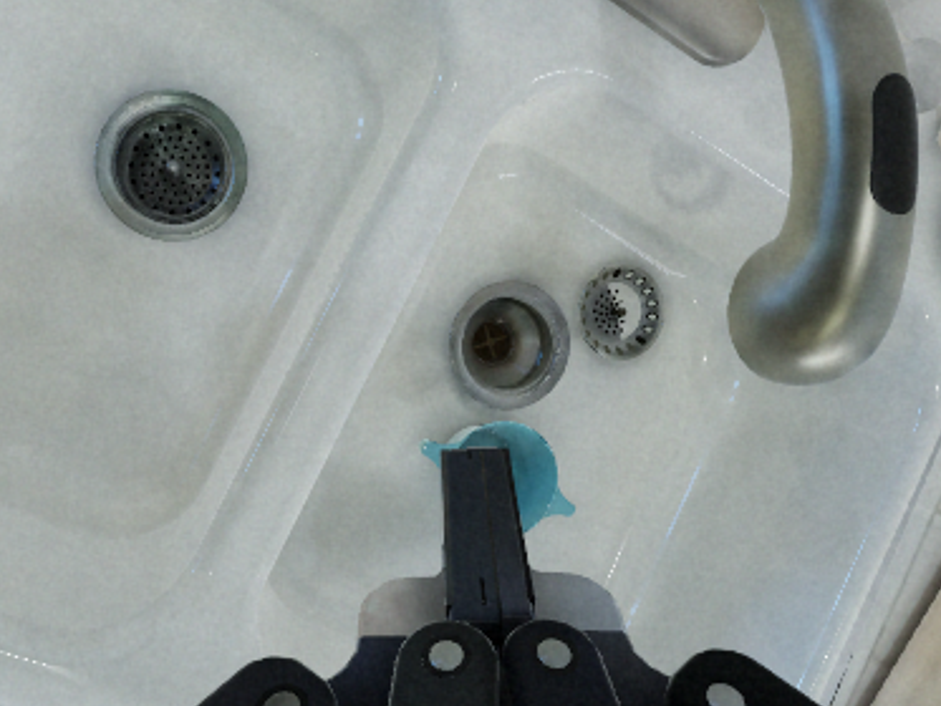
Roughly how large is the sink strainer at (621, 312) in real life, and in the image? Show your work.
Actual span ≈ 8.6 cm
Endpoints: (621, 264), (621, 359)
Apparent span = 359 - 264 = 95 px
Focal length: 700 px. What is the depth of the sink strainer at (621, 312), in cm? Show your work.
Distance = focal length * actual span / apparent span = 700 * 8.6 / 95 = 63.4 cm
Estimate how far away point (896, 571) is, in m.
0.488
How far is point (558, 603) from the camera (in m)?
0.095
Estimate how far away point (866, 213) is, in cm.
21.3
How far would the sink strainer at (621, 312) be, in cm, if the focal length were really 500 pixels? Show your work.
Distance = focal length * actual span / apparent span = 500 * 8.6 / 95 = 45.3 cm
